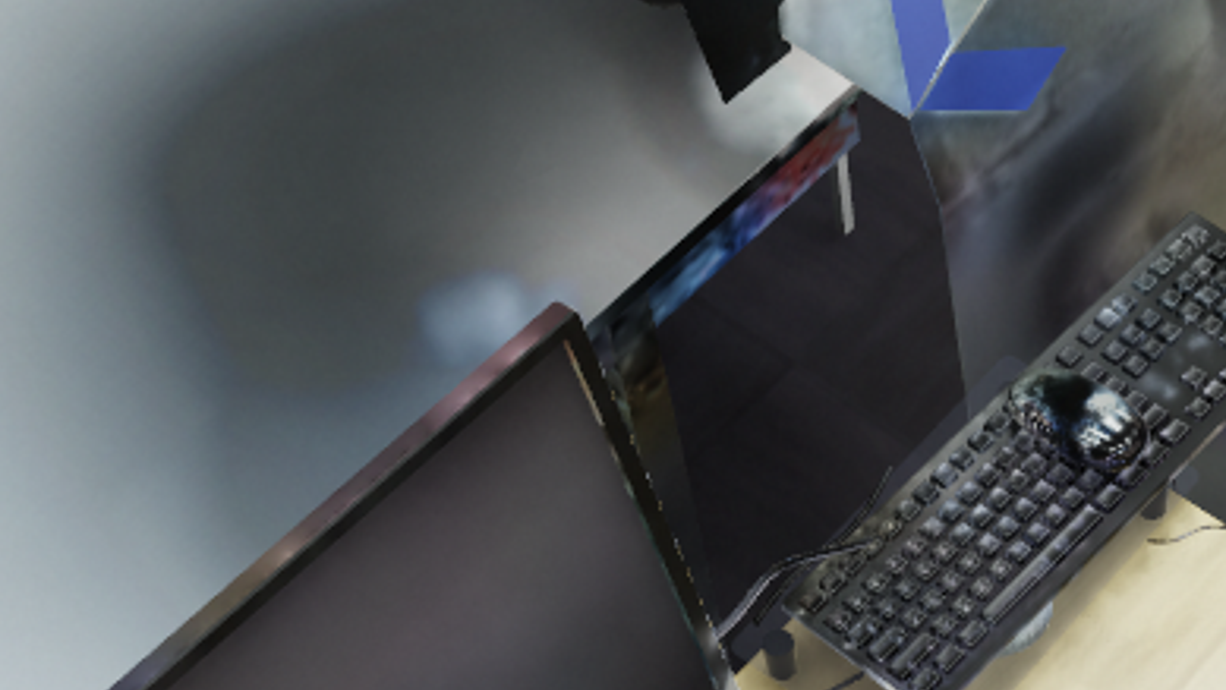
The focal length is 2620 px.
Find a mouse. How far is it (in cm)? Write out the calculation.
Position in the image: (1114, 430)
Edge pixels: (1012, 384), (1146, 451)
Size in pixels = √((1146 - 1012)² + (451 - 384)²) = 150 px
True size ≈ 10.7 cm
Distance = focal length · true size / size in pixels = 2620 · 10.7 / 150 = 186.9 cm
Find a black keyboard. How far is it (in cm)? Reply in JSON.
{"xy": [997, 486], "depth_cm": 180.3}
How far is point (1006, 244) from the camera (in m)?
2.119
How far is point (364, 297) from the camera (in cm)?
199.4
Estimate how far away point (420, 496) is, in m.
1.339
